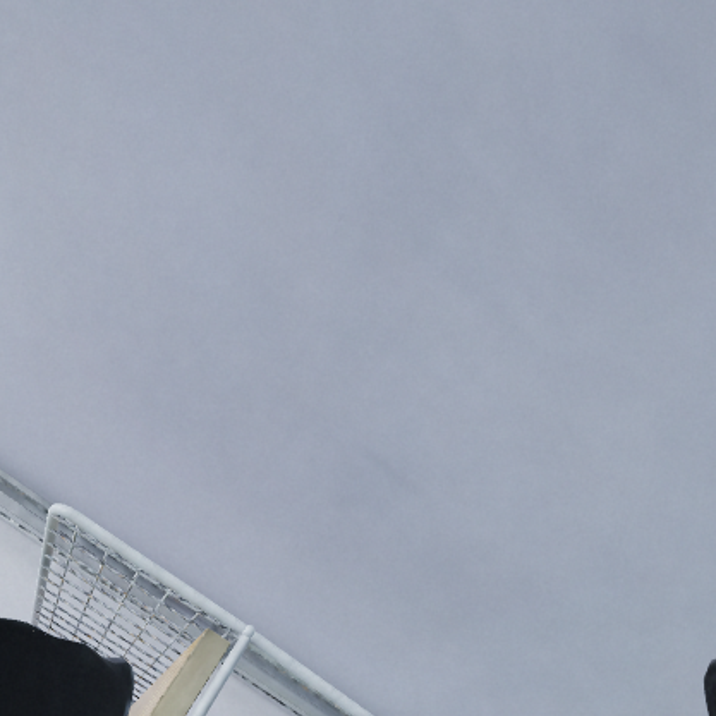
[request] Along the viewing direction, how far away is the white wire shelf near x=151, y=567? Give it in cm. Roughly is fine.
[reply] 20 cm
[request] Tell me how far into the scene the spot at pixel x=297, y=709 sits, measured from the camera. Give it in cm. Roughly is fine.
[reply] 51 cm
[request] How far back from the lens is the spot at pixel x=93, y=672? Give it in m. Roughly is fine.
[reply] 0.07 m
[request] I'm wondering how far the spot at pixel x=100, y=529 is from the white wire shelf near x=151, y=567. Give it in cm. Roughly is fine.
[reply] 2 cm
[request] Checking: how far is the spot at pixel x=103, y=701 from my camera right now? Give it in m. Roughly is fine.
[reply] 0.07 m
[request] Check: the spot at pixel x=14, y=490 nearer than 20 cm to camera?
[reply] nope
